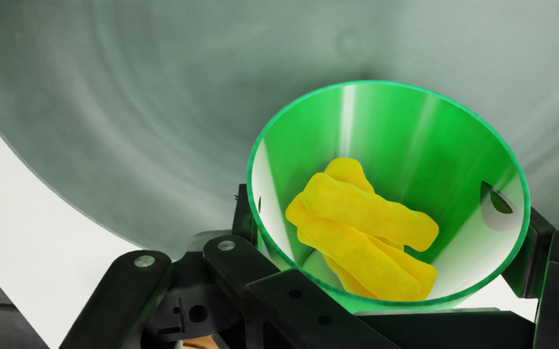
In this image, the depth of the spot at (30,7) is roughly 16.1 centimetres.
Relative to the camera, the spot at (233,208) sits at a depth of 24.4 centimetres.
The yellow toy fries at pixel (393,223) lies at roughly 16.8 centimetres from the camera.
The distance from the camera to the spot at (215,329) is 11.8 centimetres.
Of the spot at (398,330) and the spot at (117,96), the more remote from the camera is the spot at (117,96).
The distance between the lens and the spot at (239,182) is 23.7 centimetres.
